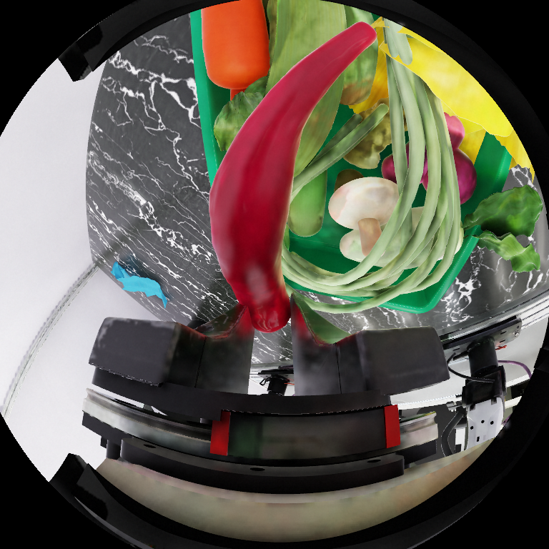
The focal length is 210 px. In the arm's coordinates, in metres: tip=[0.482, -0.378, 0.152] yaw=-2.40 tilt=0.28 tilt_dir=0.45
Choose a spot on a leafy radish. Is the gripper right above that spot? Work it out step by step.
Leafy radish: pixel (498, 223)
Spot straight below the gripper: (302, 224)
Error right in the image ~ 0.167 m
Error up in the image ~ 0.070 m
Image right, in the arm's axes = (cos(yaw), sin(yaw)) = (cos(-2.40), sin(-2.40)) = (-0.737, -0.675)
Image up, in the arm's axes = (-sin(yaw), cos(yaw)) = (0.675, -0.737)
Move = error right * image right + error up * image up = 0.167 * (-0.737, -0.675) + 0.070 * (0.675, -0.737) = (-0.076, -0.164) m
Target = tip + move = (0.482, -0.378) + (-0.076, -0.164) = (0.406, -0.542) m
Length of the move = sqrt((-0.076)**2 + (-0.164)**2) = 0.181 m
Lined up (within 0.02 m)? 0.181 >= 0.02, so no
